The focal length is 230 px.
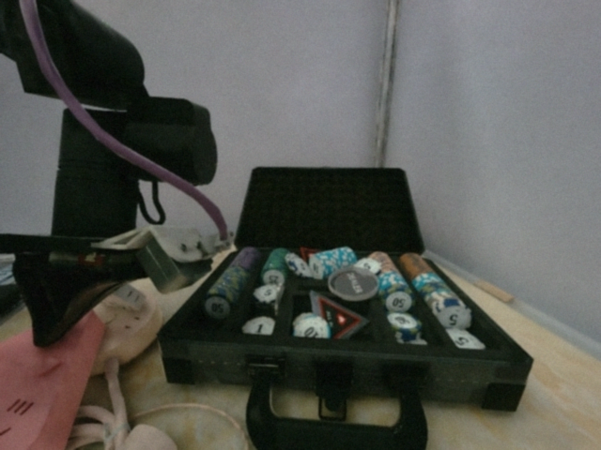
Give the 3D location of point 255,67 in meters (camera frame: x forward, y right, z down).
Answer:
(0.551, -0.105, -0.372)

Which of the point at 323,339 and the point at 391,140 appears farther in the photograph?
the point at 391,140

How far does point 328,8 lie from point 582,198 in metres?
0.612

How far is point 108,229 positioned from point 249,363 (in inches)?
6.48

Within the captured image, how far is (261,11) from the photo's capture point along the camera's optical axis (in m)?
0.521

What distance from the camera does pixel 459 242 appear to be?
18.18 inches

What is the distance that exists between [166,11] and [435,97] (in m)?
0.582

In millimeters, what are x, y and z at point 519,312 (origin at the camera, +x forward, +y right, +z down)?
(340, 318, 127)

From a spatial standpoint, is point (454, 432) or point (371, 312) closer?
point (454, 432)

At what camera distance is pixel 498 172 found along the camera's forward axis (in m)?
0.383

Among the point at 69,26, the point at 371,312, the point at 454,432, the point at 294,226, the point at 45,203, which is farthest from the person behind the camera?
the point at 45,203

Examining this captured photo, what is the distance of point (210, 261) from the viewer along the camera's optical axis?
213mm

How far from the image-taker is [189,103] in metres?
0.186

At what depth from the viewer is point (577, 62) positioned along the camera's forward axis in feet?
0.937

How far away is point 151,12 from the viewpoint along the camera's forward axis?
47.7 cm

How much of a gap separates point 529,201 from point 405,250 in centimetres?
18.5

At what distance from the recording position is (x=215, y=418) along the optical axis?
20.9 cm
